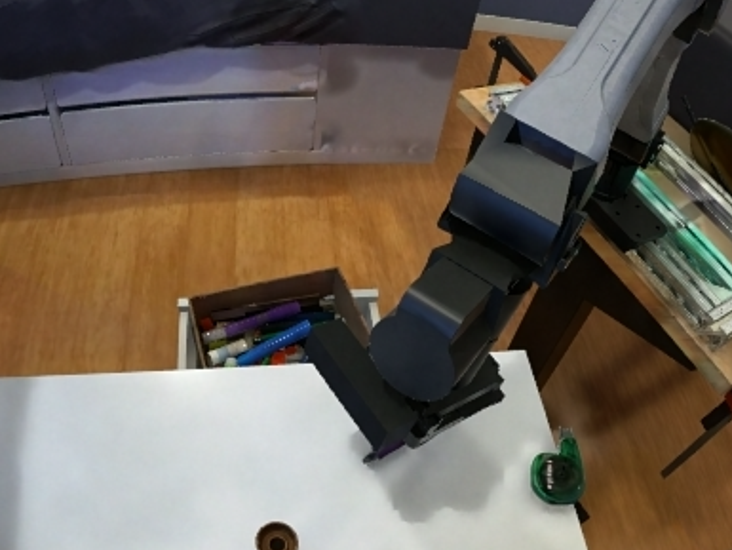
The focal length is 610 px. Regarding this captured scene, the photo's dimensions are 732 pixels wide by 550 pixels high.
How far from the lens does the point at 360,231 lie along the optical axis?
1.751m

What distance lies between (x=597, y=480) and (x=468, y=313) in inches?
46.43

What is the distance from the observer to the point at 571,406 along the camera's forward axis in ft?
4.681

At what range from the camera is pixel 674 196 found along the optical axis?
84.3cm

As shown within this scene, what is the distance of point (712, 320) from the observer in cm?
64.1

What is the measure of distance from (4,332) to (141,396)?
1.139 metres

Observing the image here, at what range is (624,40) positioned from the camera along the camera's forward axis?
12.92 inches

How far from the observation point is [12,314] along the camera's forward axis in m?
1.452

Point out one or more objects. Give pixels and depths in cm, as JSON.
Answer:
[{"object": "green tape dispenser", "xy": [550, 484], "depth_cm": 50.3}]

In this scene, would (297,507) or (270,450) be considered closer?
(297,507)

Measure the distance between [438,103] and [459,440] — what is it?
1.437 m

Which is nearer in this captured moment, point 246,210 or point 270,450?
point 270,450

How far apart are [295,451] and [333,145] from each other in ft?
4.804

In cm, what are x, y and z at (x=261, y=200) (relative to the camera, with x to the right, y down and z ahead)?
(-31.1, -22.0, 179.7)

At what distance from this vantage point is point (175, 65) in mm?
1575

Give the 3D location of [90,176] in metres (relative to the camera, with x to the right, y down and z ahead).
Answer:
(-0.875, -0.318, 1.800)

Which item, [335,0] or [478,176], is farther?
[335,0]

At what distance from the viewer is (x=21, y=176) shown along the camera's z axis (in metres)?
1.740
